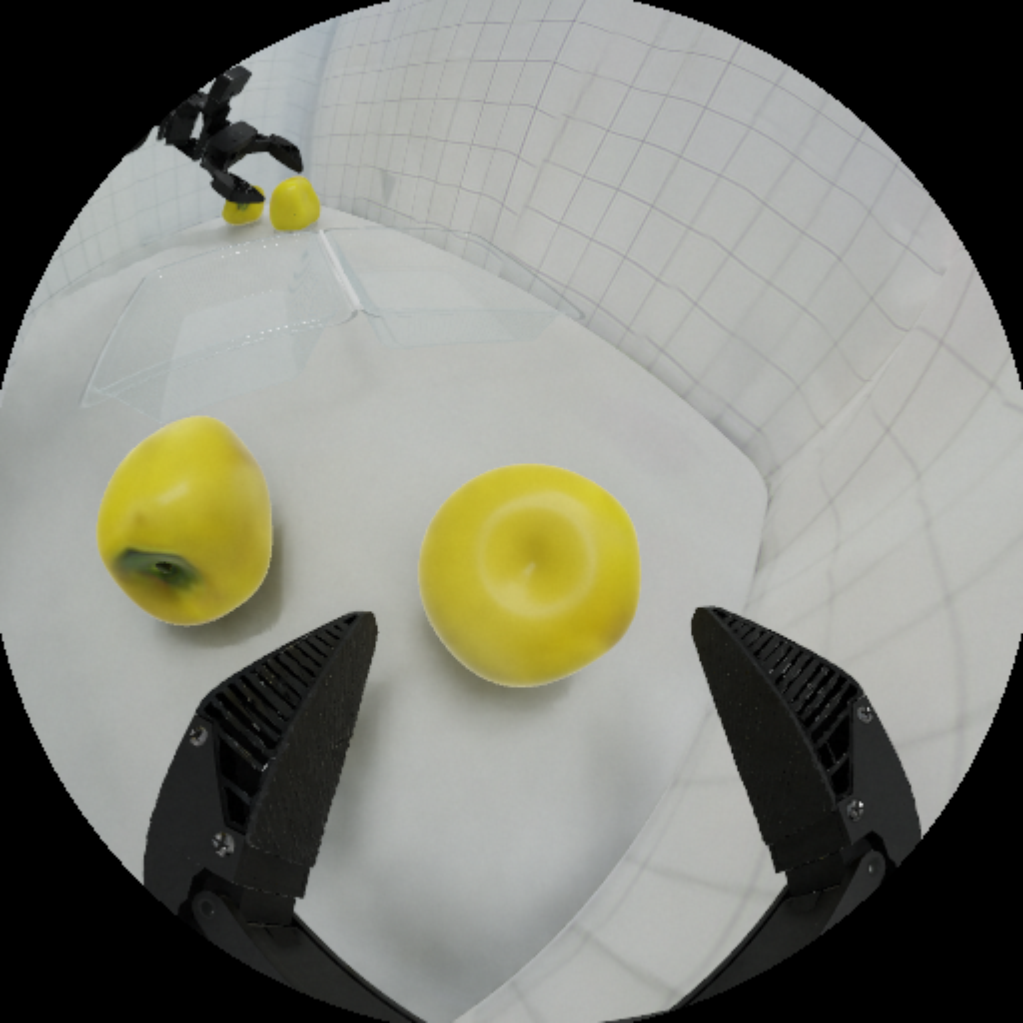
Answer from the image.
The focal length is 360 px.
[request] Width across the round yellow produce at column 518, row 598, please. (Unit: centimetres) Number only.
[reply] 6.6
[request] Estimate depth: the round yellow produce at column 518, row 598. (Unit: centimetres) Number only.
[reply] 9.4
